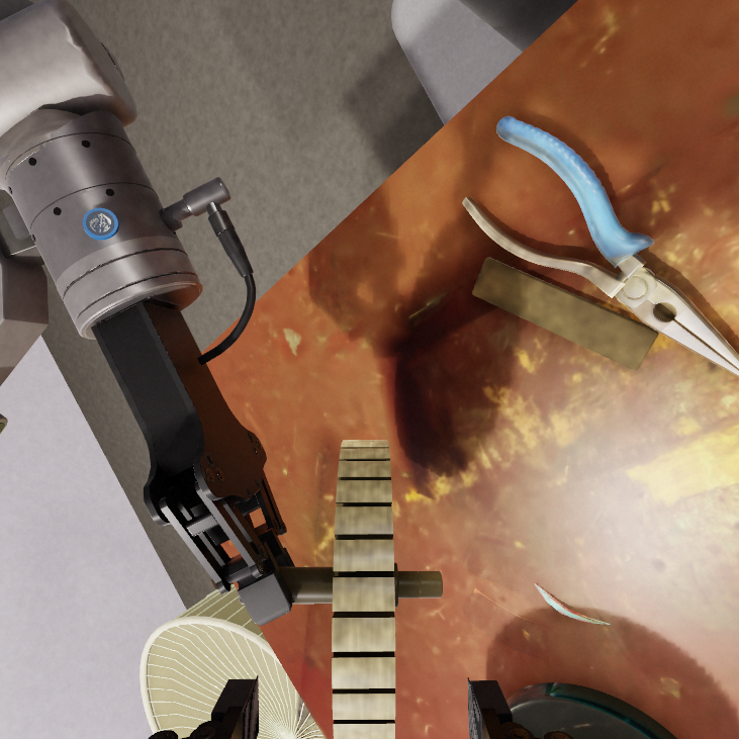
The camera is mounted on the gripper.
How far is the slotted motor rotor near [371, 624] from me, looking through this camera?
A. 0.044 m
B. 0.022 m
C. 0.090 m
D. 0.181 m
D.

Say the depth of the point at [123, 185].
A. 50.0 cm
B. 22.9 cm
B.

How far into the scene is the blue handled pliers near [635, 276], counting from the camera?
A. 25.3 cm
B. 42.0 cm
A.

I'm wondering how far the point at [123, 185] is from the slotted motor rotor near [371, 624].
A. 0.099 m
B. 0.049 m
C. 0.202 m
C.

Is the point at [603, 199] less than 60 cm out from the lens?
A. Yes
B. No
A.

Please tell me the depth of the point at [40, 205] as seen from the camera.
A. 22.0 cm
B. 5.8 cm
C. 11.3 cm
A.

